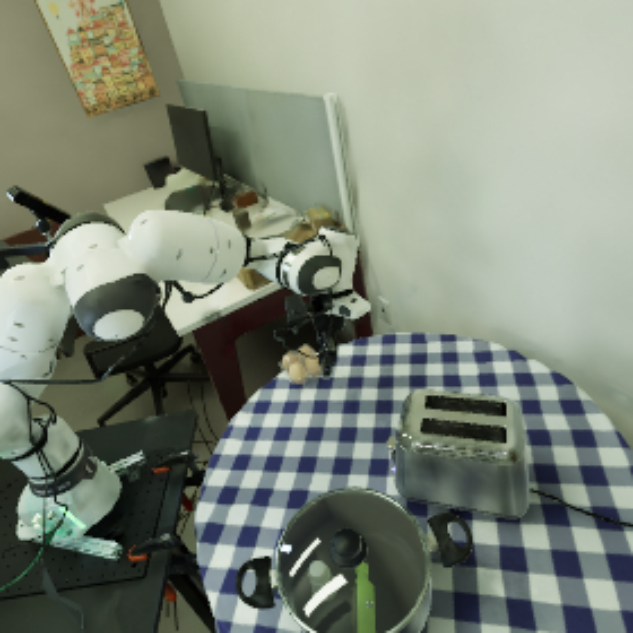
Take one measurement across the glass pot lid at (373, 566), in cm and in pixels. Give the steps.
True size ≈ 24.3 cm
Opposite edges: (276, 566), (431, 566)
Size in pixels = 431 - 276 = 155 px
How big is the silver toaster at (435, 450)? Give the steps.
True size ≈ 25.6 cm
Opposite edges: (386, 446), (526, 459)
Size in pixels = √((526 - 386)² + (459 - 446)²) = 141 px
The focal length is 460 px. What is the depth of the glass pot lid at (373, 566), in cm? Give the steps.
Distance from the camera = focal length × true size / size in pixels = 460 × 24.3 / 155 = 72.1 cm
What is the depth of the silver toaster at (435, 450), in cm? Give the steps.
Distance from the camera = focal length × true size / size in pixels = 460 × 25.6 / 141 = 83.5 cm
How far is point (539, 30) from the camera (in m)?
0.866
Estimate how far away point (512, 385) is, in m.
1.084
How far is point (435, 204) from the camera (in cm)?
134.7
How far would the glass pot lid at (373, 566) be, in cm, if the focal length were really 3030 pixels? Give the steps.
Distance from the camera = focal length × true size / size in pixels = 3030 × 24.3 / 155 = 475.0 cm
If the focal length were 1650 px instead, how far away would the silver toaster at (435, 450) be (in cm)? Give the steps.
Distance from the camera = focal length × true size / size in pixels = 1650 × 25.6 / 141 = 299.6 cm
